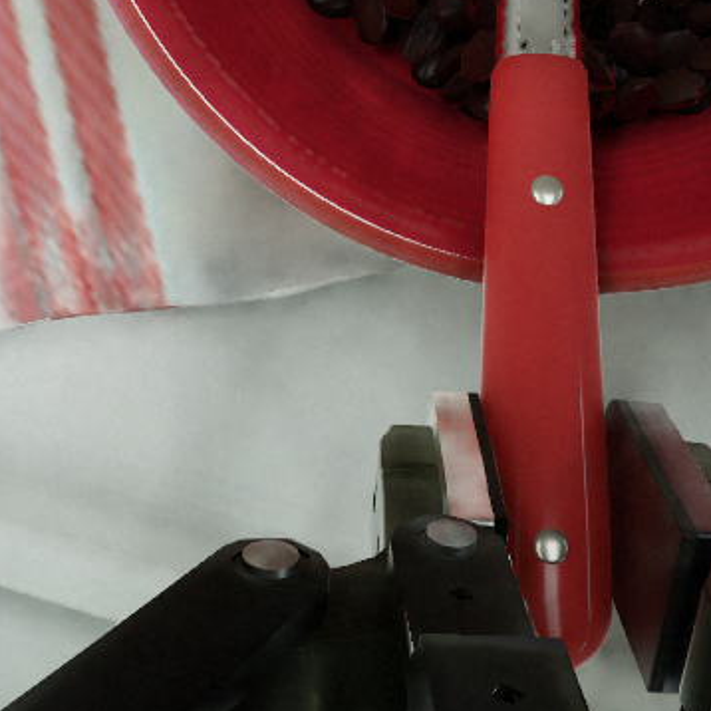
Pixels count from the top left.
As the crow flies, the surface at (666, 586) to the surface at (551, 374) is 3.5 centimetres.
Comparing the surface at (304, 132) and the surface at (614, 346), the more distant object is the surface at (614, 346).
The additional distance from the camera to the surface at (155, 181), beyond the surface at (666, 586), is 9.9 centimetres.
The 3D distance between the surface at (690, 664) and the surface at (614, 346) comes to 12.3 centimetres.
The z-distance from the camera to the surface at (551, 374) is 16.1 centimetres.
